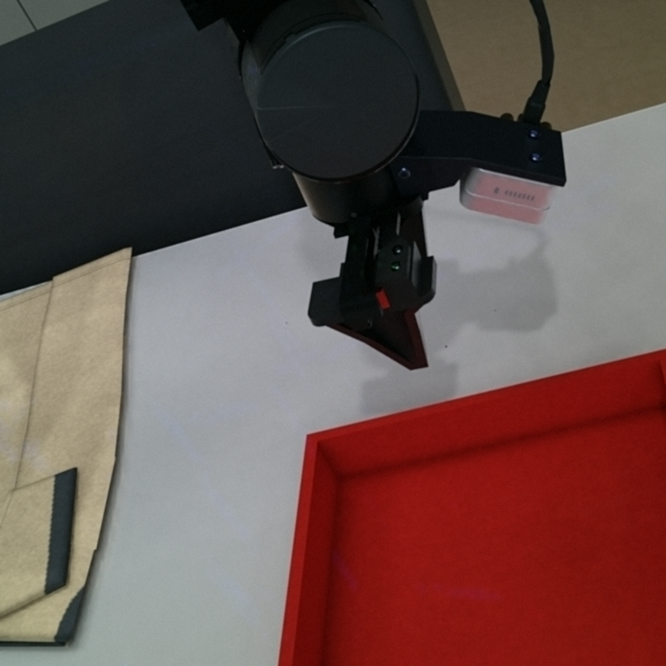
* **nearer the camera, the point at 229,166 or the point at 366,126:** The point at 366,126
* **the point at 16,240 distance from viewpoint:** 1.028 meters
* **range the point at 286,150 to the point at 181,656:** 0.325 meters
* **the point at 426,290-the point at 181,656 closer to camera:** The point at 426,290
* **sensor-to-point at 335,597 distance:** 0.575 meters
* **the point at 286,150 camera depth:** 0.399 meters
